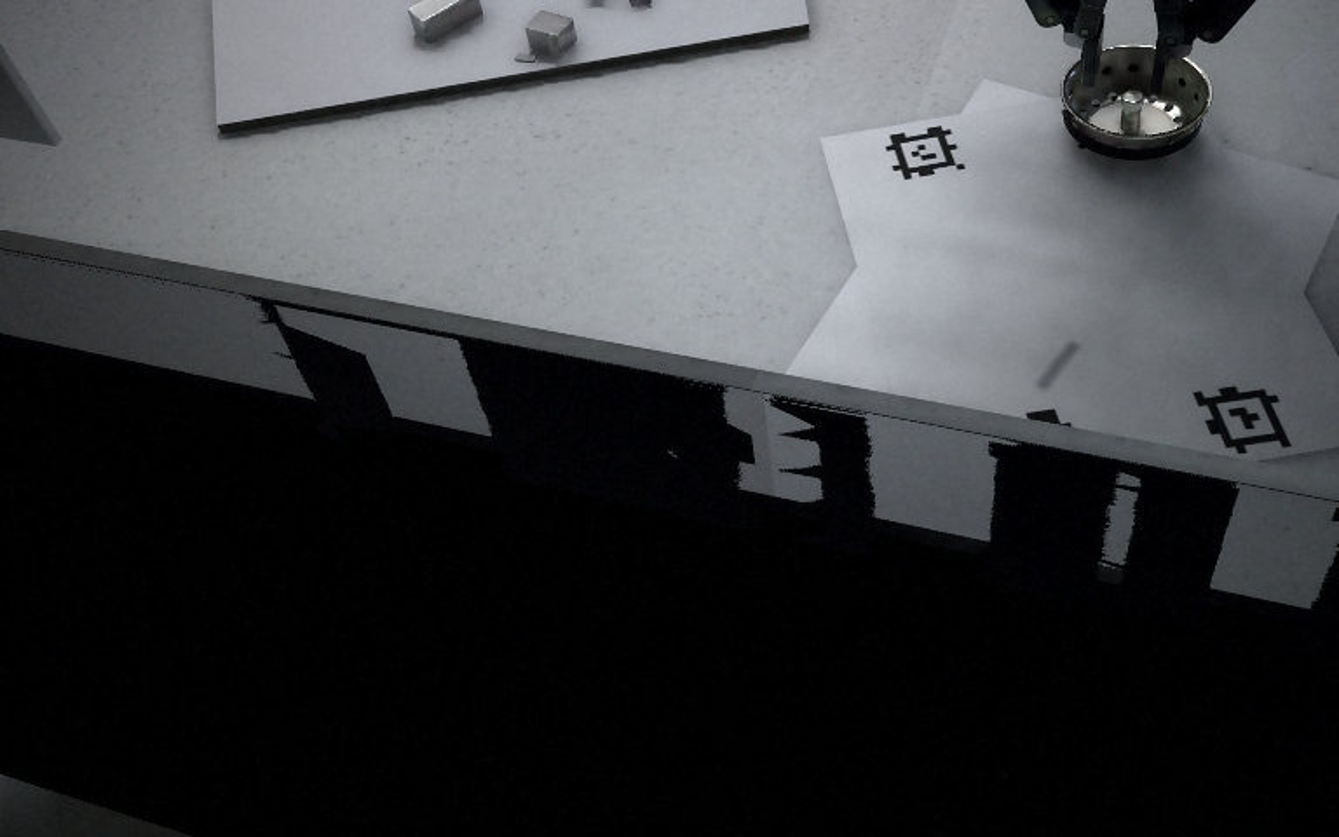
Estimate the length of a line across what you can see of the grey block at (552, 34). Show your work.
Physical span: about 3.4 cm
Edge pixels: (524, 26), (576, 41)
Span in the image = sqrt((576 - 524)^2 + (41 - 26)^2) = 54 px
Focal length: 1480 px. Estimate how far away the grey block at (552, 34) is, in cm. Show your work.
Depth = focal length * physical span / span in the image = 1480 * 3.4 / 54 = 93.2 cm
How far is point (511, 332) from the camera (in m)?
0.678
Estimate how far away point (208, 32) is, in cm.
103.1
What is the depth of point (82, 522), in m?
1.046
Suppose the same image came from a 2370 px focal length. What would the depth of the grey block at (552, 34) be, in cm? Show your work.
Depth = focal length * physical span / span in the image = 2370 * 3.4 / 54 = 149.2 cm
